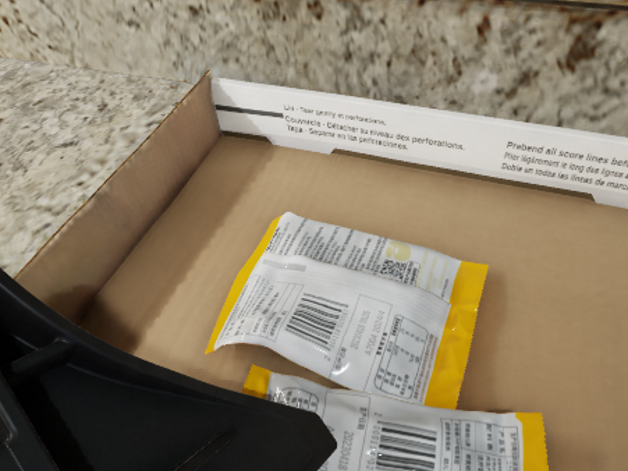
Of the surface at (568, 406) and the surface at (48, 16), the shallower in depth is the surface at (568, 406).
The range from the camera to the surface at (110, 358) is 12.1 cm.
The camera's distance to the surface at (504, 131) comes out to 28.2 cm.
Given the surface at (298, 445) and the surface at (532, 464), the farther one from the lens is the surface at (532, 464).
From the surface at (532, 464) to the surface at (48, 16) it is 42.5 cm.
